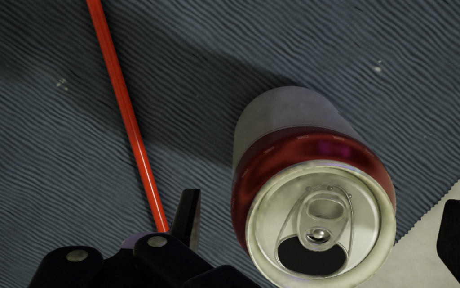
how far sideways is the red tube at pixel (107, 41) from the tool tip Left: 10.2 cm
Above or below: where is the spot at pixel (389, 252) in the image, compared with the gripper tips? Below
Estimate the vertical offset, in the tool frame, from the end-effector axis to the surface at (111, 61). Up: 4.0 cm
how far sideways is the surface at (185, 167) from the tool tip Left: 6.2 cm
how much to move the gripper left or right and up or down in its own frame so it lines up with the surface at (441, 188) Right: 9.8 cm, then down: 3.9 cm
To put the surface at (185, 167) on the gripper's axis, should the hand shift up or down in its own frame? Down
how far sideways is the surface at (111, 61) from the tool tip Left: 10.1 cm
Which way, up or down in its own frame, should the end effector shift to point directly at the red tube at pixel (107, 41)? Up
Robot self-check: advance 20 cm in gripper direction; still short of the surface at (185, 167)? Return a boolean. False
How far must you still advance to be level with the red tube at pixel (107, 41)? 9.5 cm
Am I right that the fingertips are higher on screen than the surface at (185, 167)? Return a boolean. False
